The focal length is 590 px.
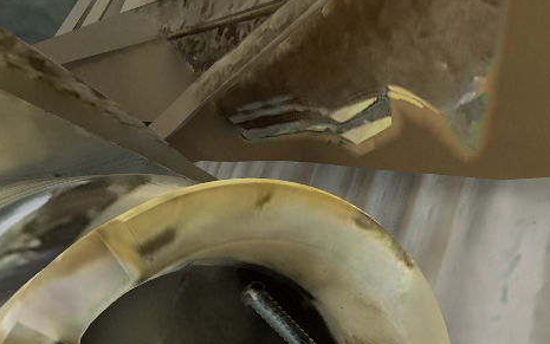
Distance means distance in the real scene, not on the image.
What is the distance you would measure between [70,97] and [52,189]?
0.180m

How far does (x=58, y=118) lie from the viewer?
0.912 ft

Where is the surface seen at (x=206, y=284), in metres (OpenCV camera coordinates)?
(-0.015, 0.025, 0.132)

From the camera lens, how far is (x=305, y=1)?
1.052 feet

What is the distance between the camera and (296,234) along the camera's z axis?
0.115m

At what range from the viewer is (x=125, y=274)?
0.105 metres

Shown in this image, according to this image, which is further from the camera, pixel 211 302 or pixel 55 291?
pixel 211 302

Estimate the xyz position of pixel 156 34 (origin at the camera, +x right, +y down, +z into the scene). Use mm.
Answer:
(-132, -153, 670)

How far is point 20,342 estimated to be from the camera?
0.090 m

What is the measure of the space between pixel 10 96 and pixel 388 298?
0.213 metres

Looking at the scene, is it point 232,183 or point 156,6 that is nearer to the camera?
point 232,183

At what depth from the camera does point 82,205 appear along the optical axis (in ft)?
0.474

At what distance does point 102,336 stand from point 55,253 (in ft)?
0.091

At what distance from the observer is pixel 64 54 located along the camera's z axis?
2.744ft

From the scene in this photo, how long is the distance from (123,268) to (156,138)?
0.235 metres

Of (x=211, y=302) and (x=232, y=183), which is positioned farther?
(x=211, y=302)

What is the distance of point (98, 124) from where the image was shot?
320 mm
